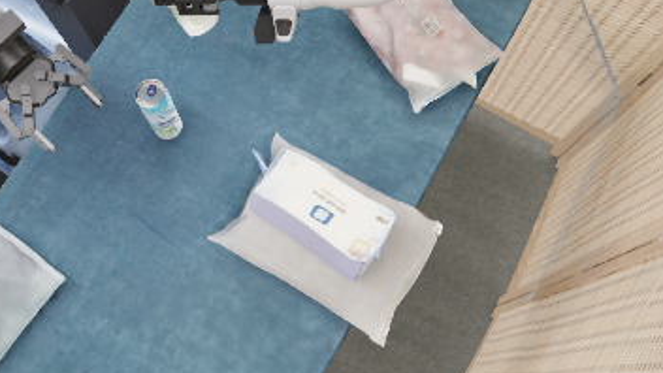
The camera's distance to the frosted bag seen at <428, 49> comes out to 122 centimetres.
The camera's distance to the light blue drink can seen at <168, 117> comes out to 114 centimetres.
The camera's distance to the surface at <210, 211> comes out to 118 centimetres.
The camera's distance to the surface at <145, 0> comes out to 131 centimetres.
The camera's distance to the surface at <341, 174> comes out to 117 centimetres.
